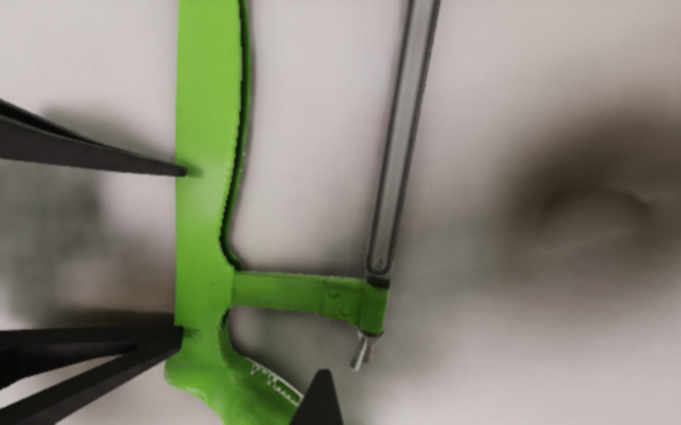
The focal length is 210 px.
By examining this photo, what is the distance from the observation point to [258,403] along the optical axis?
3.94 inches

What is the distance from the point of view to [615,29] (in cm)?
9.5

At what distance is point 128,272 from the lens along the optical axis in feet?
0.363

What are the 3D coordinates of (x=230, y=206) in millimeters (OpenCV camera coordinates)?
(-52, -3, 101)

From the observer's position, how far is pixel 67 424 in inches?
4.85

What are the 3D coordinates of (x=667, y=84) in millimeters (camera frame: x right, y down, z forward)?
(150, -59, 98)

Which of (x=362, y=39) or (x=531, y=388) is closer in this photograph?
(x=362, y=39)

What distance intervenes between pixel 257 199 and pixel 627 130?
0.180 meters

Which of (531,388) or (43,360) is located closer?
(43,360)

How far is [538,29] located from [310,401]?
16.9 centimetres

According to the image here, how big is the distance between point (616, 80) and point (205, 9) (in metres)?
0.182

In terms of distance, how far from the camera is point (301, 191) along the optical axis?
0.344 ft

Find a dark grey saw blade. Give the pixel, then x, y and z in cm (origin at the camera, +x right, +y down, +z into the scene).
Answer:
(394, 146), at (2.1, -2.5, 8.2)

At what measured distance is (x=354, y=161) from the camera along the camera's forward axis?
0.103 meters

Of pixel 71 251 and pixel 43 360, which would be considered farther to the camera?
pixel 71 251

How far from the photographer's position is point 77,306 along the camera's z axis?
11.3 centimetres

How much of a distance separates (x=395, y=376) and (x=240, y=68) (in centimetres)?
17.0

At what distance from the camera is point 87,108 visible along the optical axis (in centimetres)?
10.0
